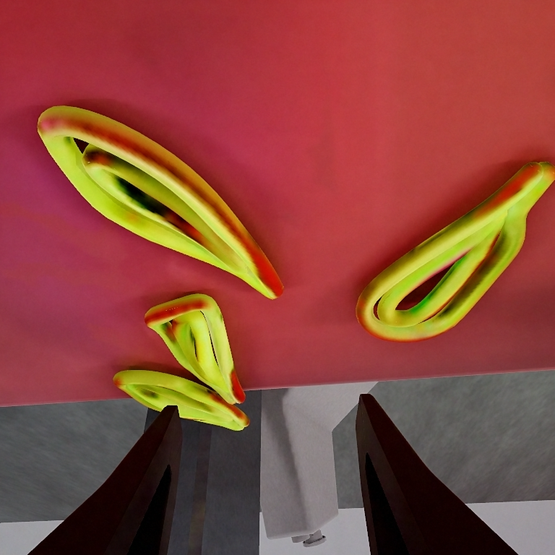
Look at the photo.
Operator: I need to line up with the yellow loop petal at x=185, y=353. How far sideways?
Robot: 33 millimetres left or so.
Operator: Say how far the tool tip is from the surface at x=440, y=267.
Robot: Distance is 67 millimetres.
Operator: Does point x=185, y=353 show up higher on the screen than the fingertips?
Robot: Yes.
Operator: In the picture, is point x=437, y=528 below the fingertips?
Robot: Yes.
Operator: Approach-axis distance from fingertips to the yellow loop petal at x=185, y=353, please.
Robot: 44 millimetres forward.
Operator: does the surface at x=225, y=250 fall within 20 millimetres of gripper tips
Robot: no
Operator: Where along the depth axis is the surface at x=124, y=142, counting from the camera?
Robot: Depth: 105 millimetres.
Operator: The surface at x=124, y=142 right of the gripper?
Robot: no
